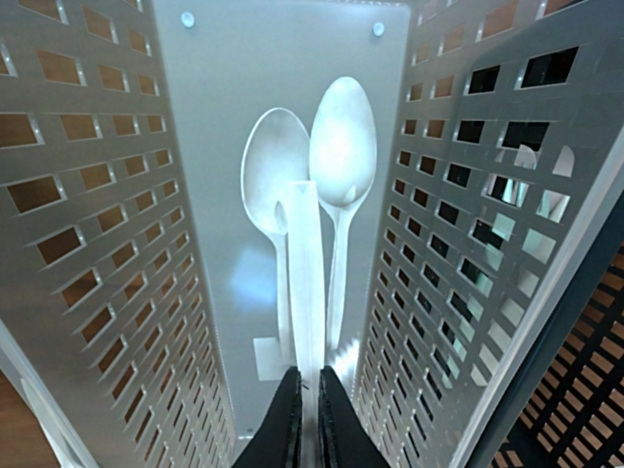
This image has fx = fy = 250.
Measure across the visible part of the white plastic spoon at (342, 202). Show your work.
Real span ≈ 13.4 cm
Opposite edges: (342, 76), (342, 314)
Apparent span = 314 − 76 = 238 px
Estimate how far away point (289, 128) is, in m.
0.108
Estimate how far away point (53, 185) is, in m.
0.127
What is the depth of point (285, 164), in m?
0.122
